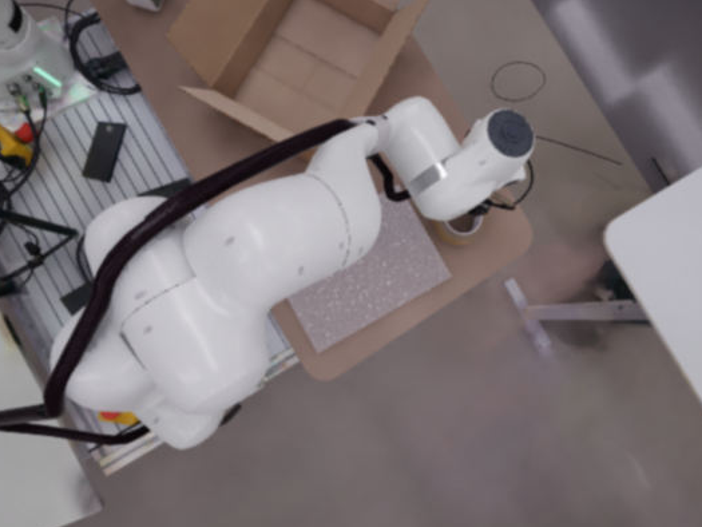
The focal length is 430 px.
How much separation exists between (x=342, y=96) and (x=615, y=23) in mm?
1820

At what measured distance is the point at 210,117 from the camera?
0.971m

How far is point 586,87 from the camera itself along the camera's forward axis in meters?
1.976

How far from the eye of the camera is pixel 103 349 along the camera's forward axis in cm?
40.7

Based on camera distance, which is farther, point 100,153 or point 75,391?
point 100,153

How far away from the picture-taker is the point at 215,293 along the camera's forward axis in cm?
38.2

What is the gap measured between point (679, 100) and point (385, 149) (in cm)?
212.8

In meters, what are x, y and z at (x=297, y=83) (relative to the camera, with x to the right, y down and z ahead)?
(-0.120, -0.406, 0.983)

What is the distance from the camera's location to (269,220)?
36.4cm

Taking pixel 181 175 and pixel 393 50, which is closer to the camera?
pixel 393 50

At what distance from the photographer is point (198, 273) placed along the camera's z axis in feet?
1.263

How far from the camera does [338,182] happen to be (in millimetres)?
425

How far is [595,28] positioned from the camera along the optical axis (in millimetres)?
2015

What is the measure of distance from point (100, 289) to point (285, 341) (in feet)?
2.291

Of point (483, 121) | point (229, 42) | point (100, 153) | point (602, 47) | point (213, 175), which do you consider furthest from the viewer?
point (602, 47)

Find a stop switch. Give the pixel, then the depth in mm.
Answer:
[2, 150], 994 mm

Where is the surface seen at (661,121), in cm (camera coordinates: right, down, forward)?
(145.7, -66.8, 196.7)

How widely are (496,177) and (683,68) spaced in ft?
7.039
